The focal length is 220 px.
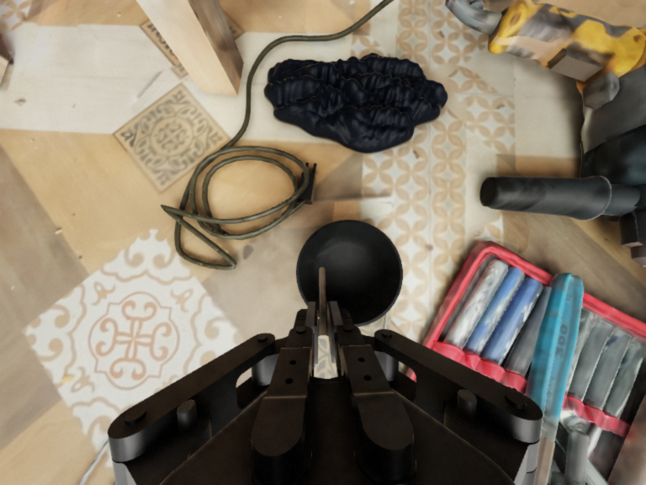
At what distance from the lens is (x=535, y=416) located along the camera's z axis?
0.204 ft

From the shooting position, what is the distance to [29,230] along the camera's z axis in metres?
0.27

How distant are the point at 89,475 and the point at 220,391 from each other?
12.06 inches

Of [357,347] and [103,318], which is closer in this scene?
[357,347]

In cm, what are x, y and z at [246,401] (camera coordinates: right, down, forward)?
(-3.2, 6.7, 9.2)

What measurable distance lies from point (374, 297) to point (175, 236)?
0.24 metres

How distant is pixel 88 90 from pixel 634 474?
72.8 cm

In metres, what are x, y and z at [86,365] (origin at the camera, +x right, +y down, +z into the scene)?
(-0.263, 0.137, 0.241)

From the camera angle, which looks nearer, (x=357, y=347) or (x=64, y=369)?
(x=357, y=347)

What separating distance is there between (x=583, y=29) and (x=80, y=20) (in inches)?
24.88

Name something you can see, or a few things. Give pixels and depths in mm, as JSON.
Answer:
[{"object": "dark blue cloth", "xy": [394, 105], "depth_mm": 259}, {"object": "blue tool handle", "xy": [516, 322], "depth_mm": 223}, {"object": "whitish screwdriver handle", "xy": [486, 288], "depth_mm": 228}, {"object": "wooden stool", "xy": [208, 37], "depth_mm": 216}, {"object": "coiled cord", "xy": [305, 198], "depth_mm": 248}, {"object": "thin brown rod", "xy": [322, 318], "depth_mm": 155}]

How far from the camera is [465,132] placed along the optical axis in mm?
272

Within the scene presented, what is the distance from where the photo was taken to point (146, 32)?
0.31 metres

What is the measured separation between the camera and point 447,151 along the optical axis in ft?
0.88

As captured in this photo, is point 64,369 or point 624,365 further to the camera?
point 64,369

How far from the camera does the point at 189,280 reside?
9.95 inches

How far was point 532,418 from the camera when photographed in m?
0.06

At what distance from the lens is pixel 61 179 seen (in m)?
0.28
